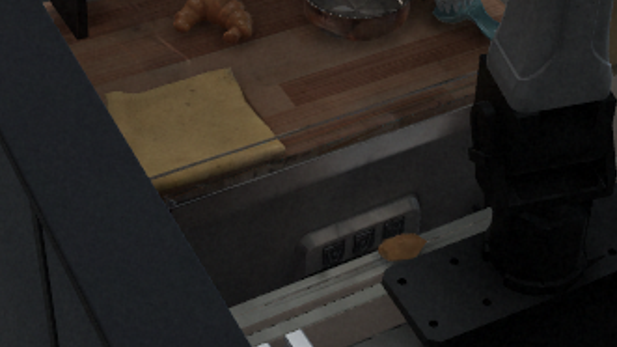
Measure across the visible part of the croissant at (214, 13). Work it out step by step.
Physical size: about 5.7 cm
Edges: (184, 7), (251, 21)
Size in the image = sqrt((251 - 184)^2 + (21 - 7)^2) = 68 px
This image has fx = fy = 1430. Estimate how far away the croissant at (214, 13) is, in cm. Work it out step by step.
Depth = focal length * physical size / size in the image = 1430 * 5.7 / 68 = 119.9 cm
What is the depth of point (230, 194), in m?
1.089
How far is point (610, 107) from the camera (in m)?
0.871
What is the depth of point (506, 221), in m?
0.911
